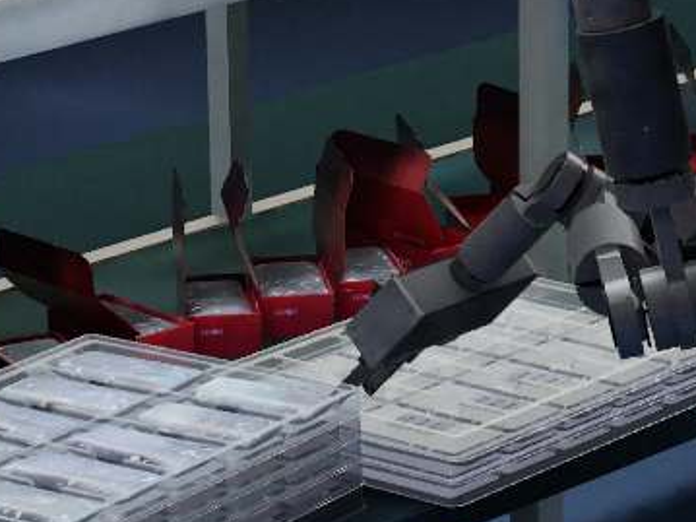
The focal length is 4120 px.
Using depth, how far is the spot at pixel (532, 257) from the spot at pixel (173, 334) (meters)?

0.42

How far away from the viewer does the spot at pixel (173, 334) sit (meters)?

3.85

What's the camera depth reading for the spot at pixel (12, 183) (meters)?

4.52

